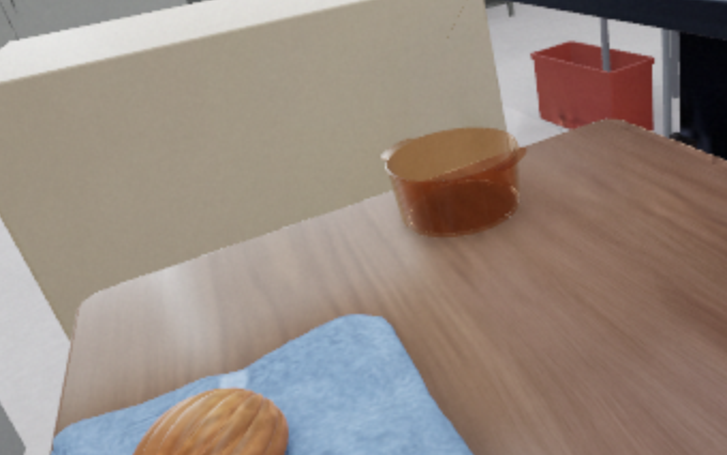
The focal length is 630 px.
[request] Camera distance of the spot at (599, 406) in inches? Leave out the unit.
[reply] 9.3
[request] The spot at (477, 394) nearer to the lens than the translucent bowl at (462, 193)? True or false?
[reply] True
[request] Need depth of the spot at (443, 297) from the camera. Measure in inches. Leave out the unit.
[reply] 12.9
[request] If I'm looking through this camera, how far away is the spot at (524, 231) in inches? Leave out the unit.
[reply] 14.3
[request] How far do you reckon the spot at (443, 297) is from the translucent bowl at (462, 193) in inches? Leave out the unit.
[reply] 2.6
[request] Has the spot at (559, 428) got more than 6 inches of space between it and the camera? True or false?
[reply] True
[request] Depth comparison between the spot at (655, 186) and the spot at (640, 381): which is farther?
[reply] spot at (655, 186)
